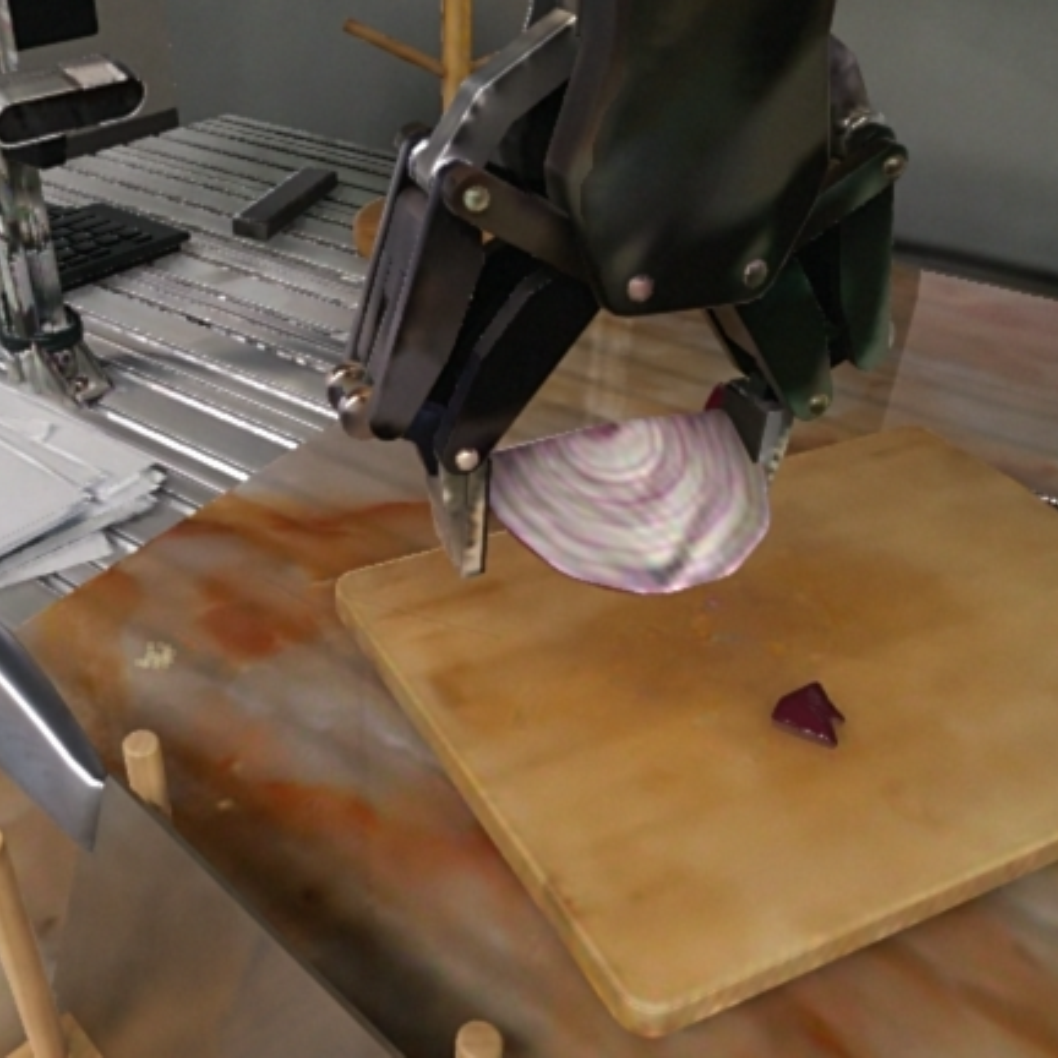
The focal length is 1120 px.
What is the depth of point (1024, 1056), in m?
0.324
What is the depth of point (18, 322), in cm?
64.2
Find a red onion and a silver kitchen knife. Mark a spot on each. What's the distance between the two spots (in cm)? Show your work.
Red onion: pixel (601, 483), depth: about 29.5 cm
Silver kitchen knife: pixel (140, 914), depth: about 28.8 cm
Gap across the image: about 16.3 cm
Depth gap = 29.5 - 28.8 = 0.7 cm
Straight-line distance = sqrt(gap across the image^2 + depth gap^2) = sqrt(16.3^2 + 0.7^2) = 16.3 cm
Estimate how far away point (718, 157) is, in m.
0.231
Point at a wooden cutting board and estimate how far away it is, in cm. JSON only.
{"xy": [655, 787], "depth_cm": 38.9}
